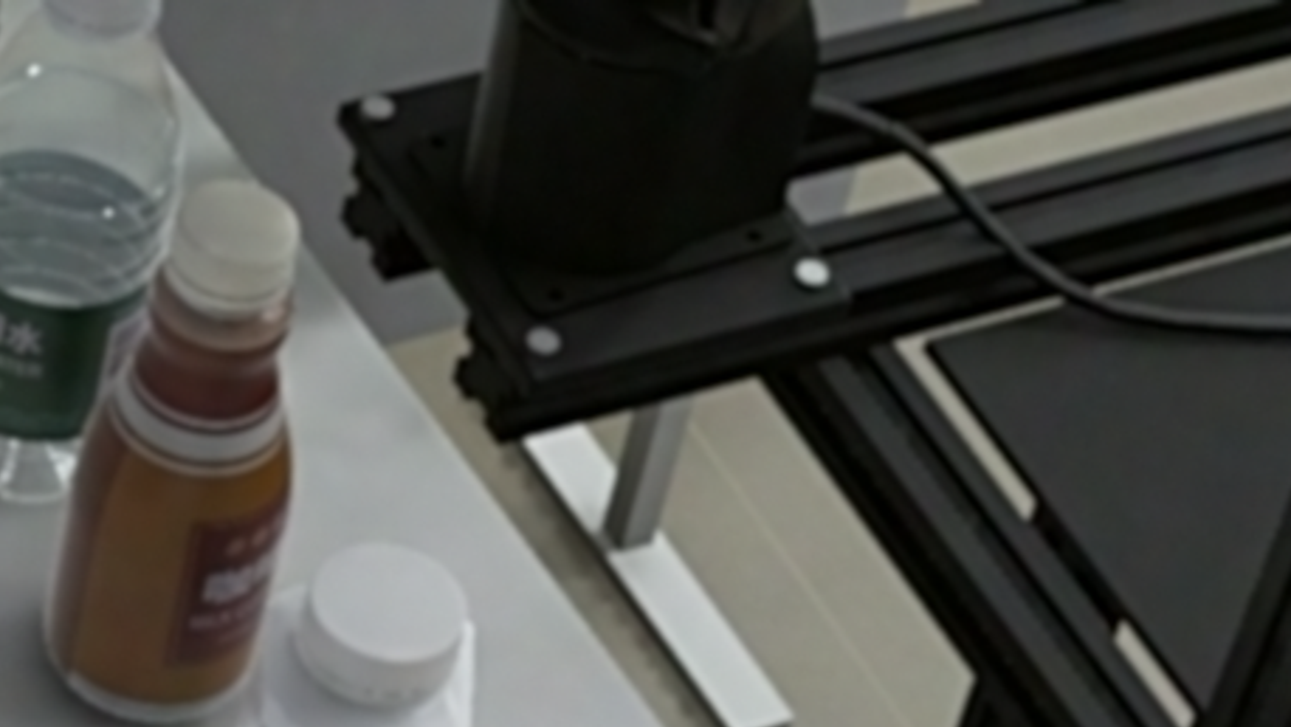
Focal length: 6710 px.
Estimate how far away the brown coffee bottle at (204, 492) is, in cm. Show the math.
Physical size ~ 5.7 cm
Endpoints: (73, 466), (289, 510)
Size in the image = sqrt((289 - 73)**2 + (510 - 466)**2) = 220 px
Depth = focal length * physical size / size in the image = 6710 * 5.7 / 220 = 173.8 cm
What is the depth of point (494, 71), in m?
1.96
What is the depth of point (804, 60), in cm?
197.2
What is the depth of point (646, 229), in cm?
197.9
